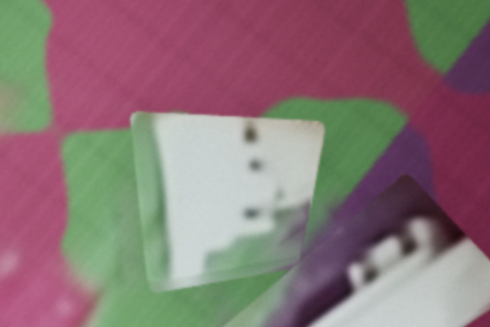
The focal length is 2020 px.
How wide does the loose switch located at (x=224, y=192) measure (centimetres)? 3.7 centimeters
